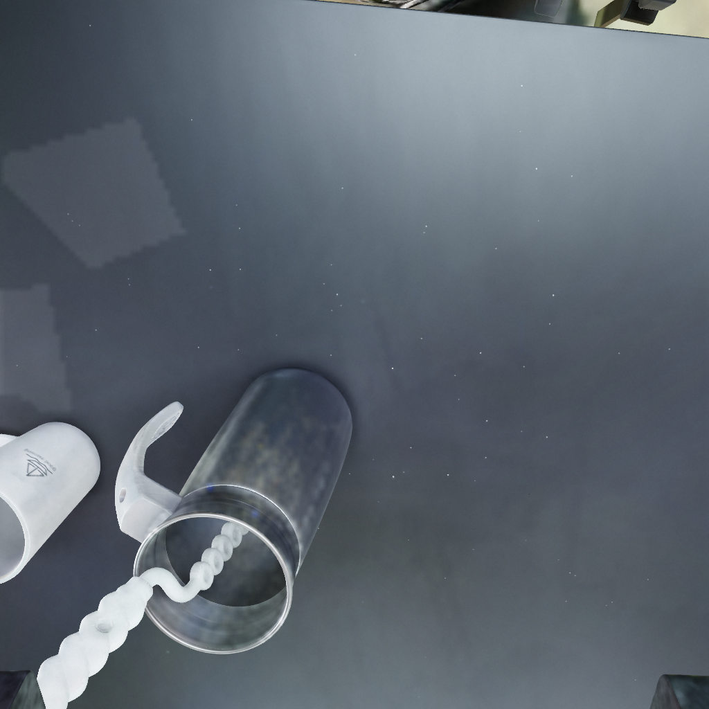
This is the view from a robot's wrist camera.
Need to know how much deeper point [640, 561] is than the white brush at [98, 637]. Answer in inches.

~10.1 inches

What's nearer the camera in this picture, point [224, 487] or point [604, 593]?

point [224, 487]

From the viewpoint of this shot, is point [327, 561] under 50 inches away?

yes

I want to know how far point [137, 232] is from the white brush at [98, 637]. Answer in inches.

~12.8 inches

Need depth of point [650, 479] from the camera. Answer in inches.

~22.4 inches

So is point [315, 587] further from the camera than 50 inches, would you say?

no

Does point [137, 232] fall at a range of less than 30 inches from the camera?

yes

